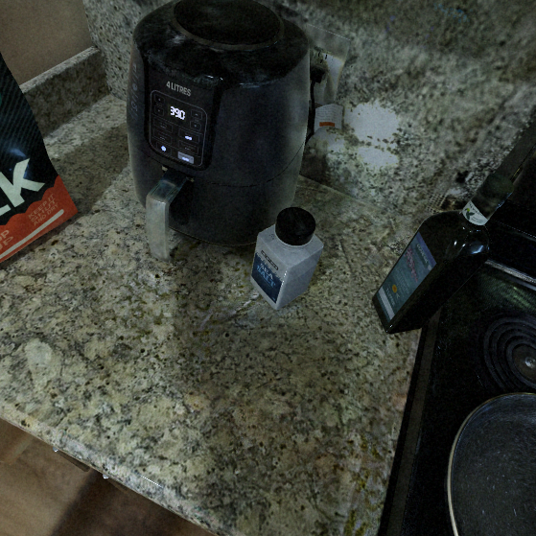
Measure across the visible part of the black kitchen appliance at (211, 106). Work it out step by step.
True size: about 25.1 cm
Edges: (126, 98), (307, 117)
Size in the image = sqrt((307 - 126)^2 + (117 - 98)^2) = 182 px
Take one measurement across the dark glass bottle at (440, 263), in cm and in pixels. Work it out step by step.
True size: about 9.7 cm
Edges: (413, 236), (462, 284)
Size in the image = sqrt((462 - 413)^2 + (284 - 236)^2) = 69 px
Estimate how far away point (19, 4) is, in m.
0.64
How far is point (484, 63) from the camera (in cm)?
56.3
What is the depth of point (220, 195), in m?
0.57
